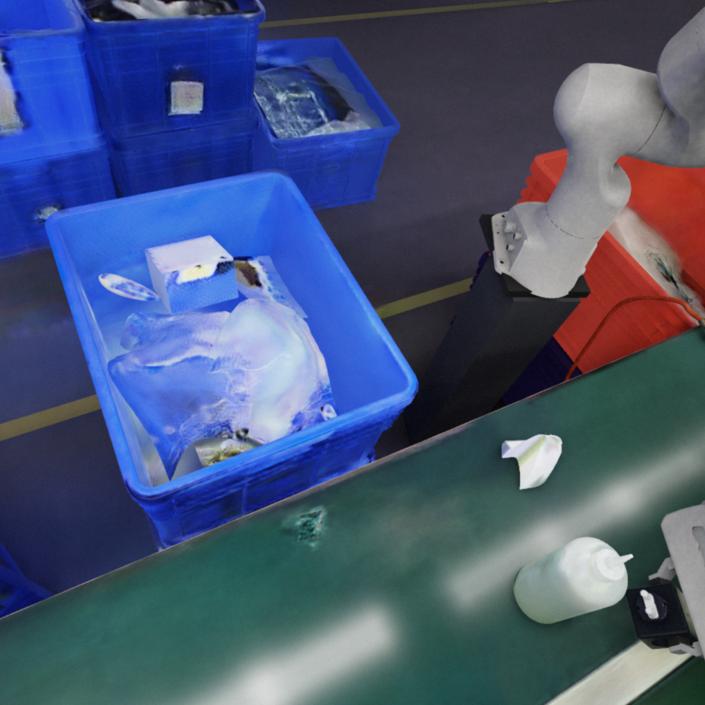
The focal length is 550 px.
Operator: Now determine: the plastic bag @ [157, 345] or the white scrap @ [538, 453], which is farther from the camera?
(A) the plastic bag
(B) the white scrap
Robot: A
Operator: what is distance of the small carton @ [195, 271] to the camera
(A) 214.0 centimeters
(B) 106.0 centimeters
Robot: B
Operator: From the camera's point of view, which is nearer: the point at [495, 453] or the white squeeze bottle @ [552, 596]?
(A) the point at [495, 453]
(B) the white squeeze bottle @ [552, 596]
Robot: B
